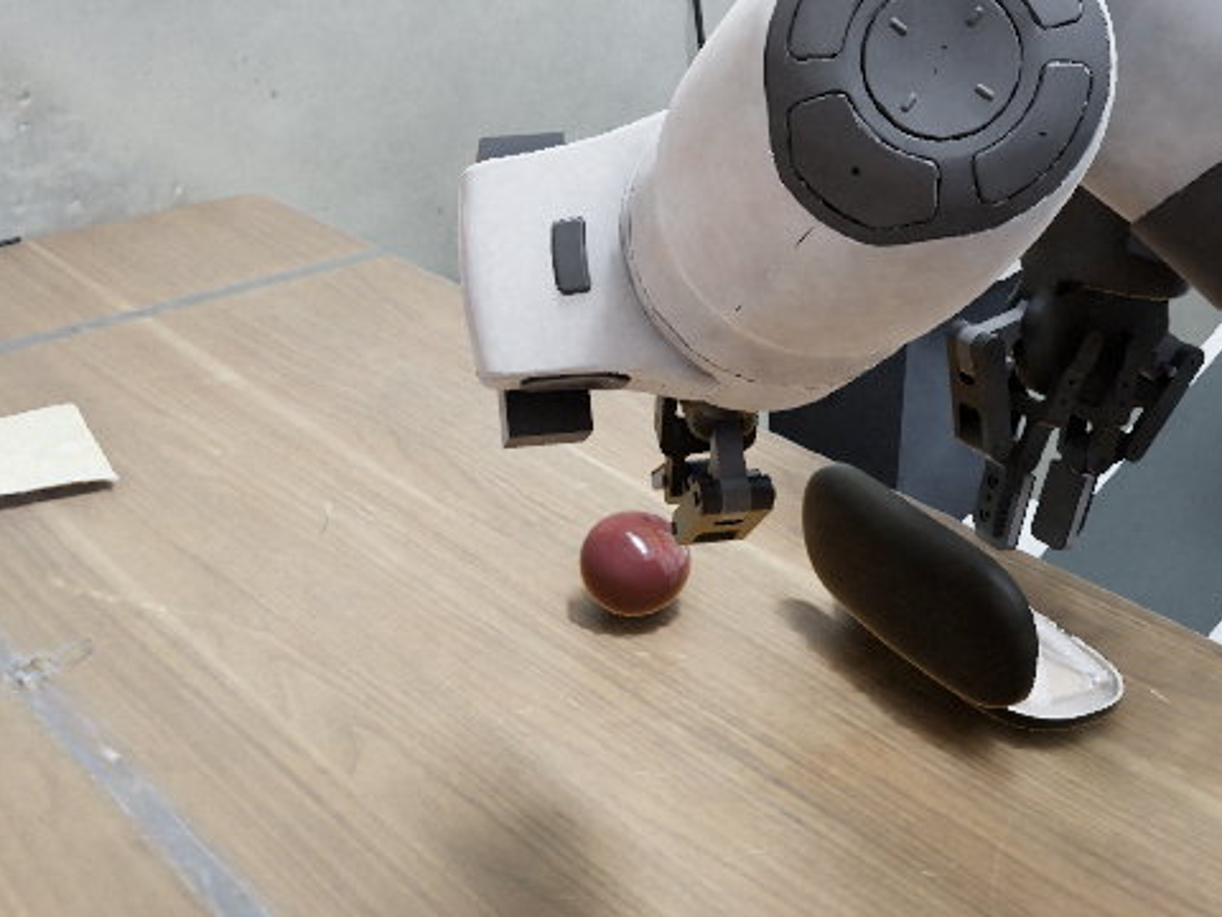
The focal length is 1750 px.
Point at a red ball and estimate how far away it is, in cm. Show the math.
Location: (622, 561)
Endpoints: (598, 519), (666, 604)
Size in the image = √((666 - 598)² + (604 - 519)²) = 109 px
True size ≈ 5.3 cm
Depth = focal length × true size / size in the image = 1750 × 5.3 / 109 = 85.1 cm
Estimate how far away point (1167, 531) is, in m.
1.24
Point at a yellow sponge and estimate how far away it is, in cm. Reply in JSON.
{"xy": [14, 467], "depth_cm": 101.6}
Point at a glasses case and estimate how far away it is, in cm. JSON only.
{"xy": [989, 632], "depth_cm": 73.6}
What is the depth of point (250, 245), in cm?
142.7
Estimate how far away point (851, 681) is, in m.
0.82
